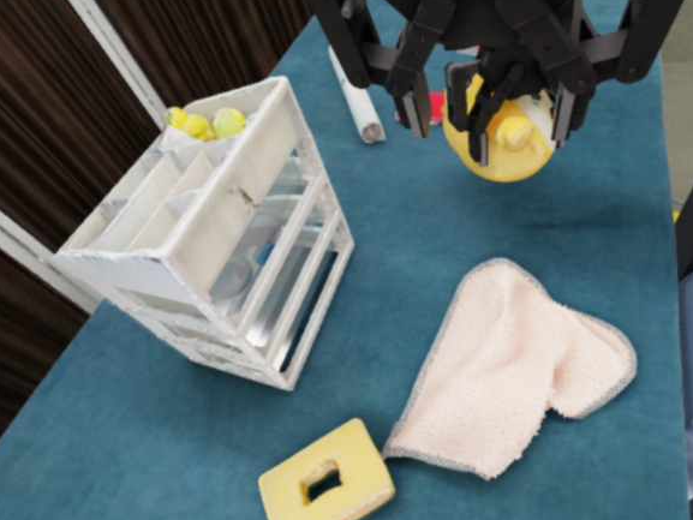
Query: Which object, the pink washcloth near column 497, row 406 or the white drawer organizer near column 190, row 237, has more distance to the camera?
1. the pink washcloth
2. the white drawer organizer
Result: 1
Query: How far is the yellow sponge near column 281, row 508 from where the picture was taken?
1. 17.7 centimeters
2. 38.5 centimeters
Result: 2
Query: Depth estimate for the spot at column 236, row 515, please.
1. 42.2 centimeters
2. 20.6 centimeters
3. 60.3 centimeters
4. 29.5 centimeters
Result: 1
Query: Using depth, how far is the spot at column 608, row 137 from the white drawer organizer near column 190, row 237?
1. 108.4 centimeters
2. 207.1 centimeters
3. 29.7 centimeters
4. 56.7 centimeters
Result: 4
